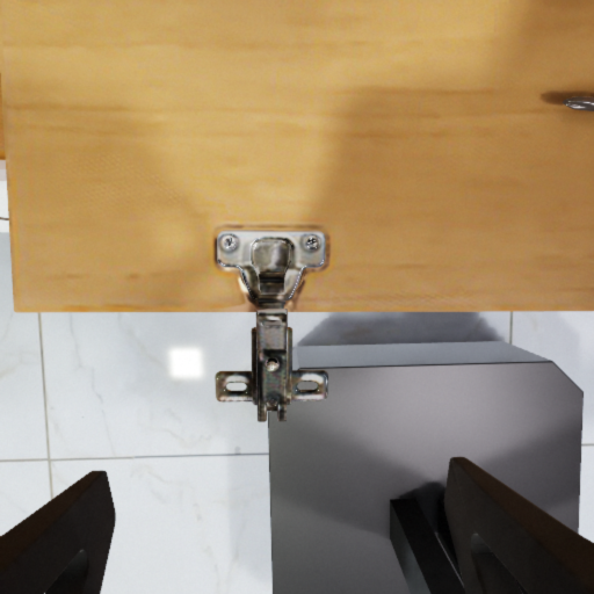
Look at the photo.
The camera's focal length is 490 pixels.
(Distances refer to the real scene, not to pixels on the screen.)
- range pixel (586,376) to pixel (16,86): 1323 millimeters.
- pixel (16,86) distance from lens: 185 millimeters.
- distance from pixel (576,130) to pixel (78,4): 201 millimeters.
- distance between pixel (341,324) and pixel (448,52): 980 millimeters.
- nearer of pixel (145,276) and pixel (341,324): Pixel (145,276).
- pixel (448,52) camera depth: 192 millimeters.
